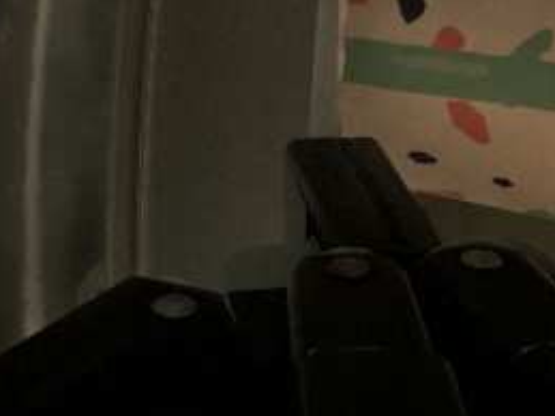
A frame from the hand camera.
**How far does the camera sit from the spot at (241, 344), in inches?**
Roughly 4.9 in.

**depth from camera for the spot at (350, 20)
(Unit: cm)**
Estimated at 24.1 cm.

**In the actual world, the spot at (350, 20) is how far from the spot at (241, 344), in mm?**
~128 mm

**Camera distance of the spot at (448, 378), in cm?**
The depth is 10.1 cm.

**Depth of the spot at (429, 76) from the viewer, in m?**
Roughly 0.239 m from the viewpoint.

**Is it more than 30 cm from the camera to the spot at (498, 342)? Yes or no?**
no

